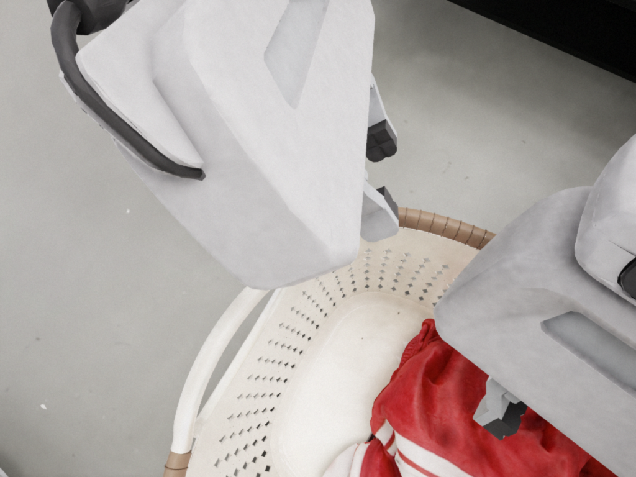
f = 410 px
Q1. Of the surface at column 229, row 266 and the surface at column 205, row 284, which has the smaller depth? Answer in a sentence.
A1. Between the surface at column 229, row 266 and the surface at column 205, row 284, the lens is nearest to the surface at column 229, row 266.

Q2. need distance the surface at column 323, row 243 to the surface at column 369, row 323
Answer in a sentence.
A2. Going straight from the surface at column 323, row 243 to the surface at column 369, row 323 covers 10.3 in.

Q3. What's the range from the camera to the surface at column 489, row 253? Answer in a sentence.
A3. The distance from the camera to the surface at column 489, row 253 comes out to 5.9 in.

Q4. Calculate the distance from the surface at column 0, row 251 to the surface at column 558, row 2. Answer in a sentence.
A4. The distance separating the surface at column 0, row 251 and the surface at column 558, row 2 is roughly 22.7 in.

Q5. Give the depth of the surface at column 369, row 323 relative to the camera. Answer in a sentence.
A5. The surface at column 369, row 323 appears at a camera distance of 13.9 in.

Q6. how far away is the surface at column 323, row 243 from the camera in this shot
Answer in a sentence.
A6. The distance from the camera to the surface at column 323, row 243 is 4.1 in.

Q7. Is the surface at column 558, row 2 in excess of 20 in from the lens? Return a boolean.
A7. false

